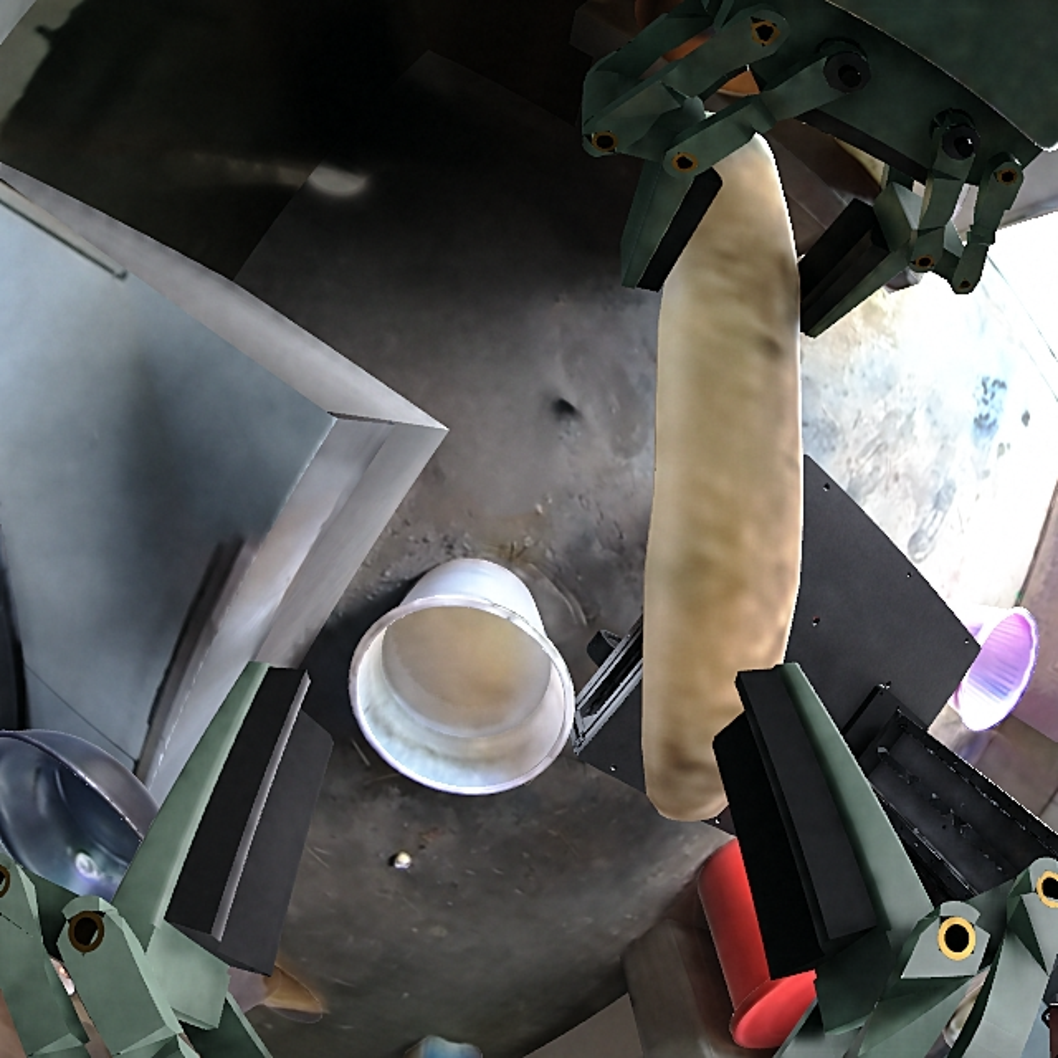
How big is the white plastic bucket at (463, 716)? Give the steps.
Actual span ≈ 33.4 cm
Edges: (411, 591), (508, 789)
Span in the image = sqrt((508 - 411)^2 + (789 - 591)^2) = 220 px
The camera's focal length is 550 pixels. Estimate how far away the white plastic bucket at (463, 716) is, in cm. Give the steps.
Depth = focal length * actual span / span in the image = 550 * 33.4 / 220 = 83.5 cm
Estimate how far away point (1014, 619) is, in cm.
93.1
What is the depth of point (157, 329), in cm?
26.2
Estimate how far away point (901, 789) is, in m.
0.641
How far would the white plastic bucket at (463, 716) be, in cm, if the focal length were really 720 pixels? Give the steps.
Depth = focal length * actual span / span in the image = 720 * 33.4 / 220 = 109.3 cm
